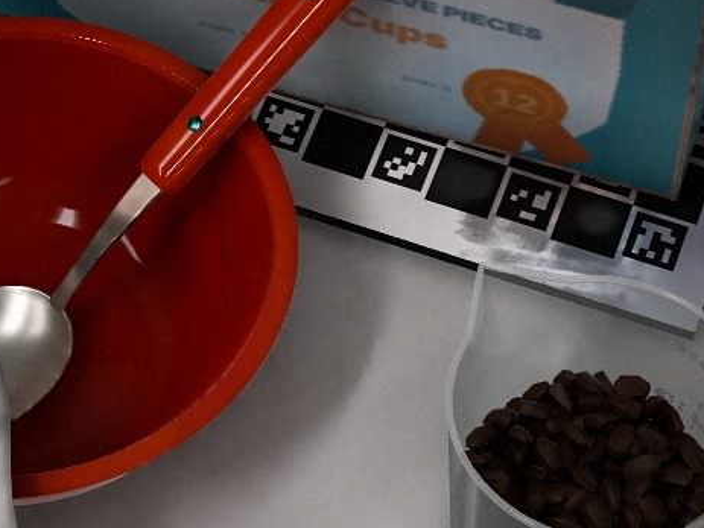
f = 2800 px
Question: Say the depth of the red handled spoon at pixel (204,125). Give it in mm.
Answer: 792 millimeters.

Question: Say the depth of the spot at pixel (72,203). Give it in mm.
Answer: 842 millimeters.

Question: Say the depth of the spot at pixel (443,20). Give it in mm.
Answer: 810 millimeters.

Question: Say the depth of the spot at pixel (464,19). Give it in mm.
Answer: 807 millimeters.

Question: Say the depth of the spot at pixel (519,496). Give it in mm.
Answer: 754 millimeters.

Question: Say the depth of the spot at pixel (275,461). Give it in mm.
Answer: 803 millimeters.

